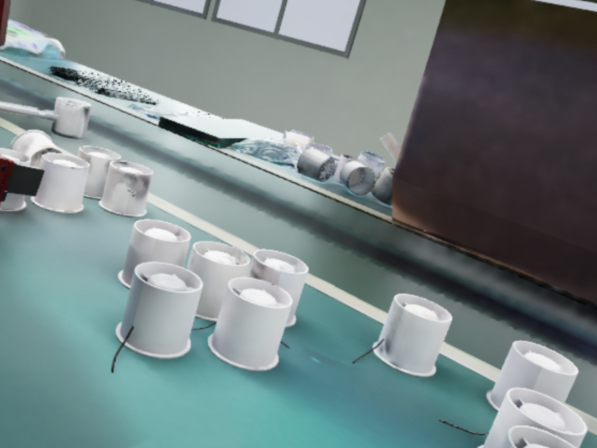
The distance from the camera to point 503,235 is 102.1 centimeters.
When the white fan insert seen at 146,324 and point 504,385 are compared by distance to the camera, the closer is the white fan insert seen at 146,324.
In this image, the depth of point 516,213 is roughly 100.8 centimeters.
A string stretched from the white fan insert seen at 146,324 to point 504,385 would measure 29.2 centimeters.
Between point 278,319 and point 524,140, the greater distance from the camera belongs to point 524,140.
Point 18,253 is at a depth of 52.8 centimeters.
